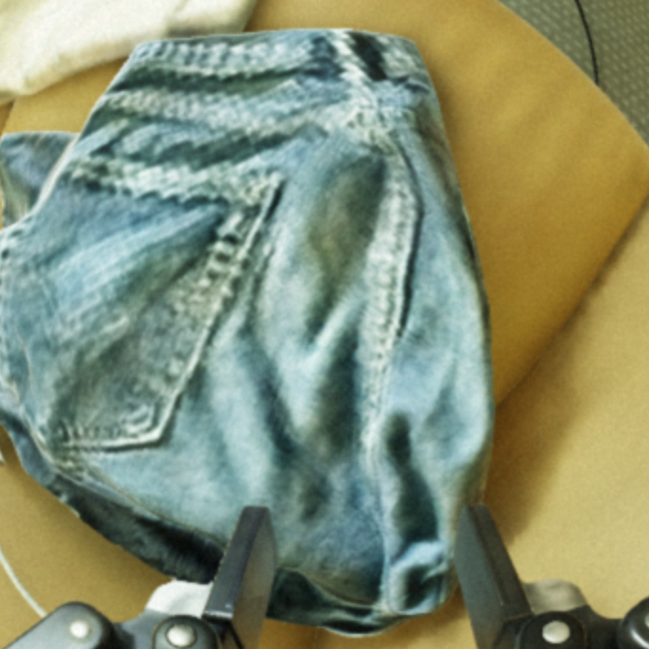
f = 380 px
<question>Need depth of the cream cloth at column 101, row 19 from the camera. Measure in inches. Just the number.</question>
<answer>7.1</answer>
<question>distance from camera to the blue denim jeans at column 253, row 352 in inches? Just the number.</question>
<answer>6.6</answer>
<question>Depth estimate for the spot at pixel column 488, row 528, please. Measure in inches. Just the number.</question>
<answer>2.9</answer>
<question>what is distance of the spot at pixel column 238, row 488 to the camera
Measure in inches. Just the number.</question>
<answer>6.0</answer>
<question>Which object lies further away from the lens, the spot at pixel column 630, row 241 or the spot at pixel column 534, row 519?</question>
<answer>spot at pixel column 630, row 241</answer>
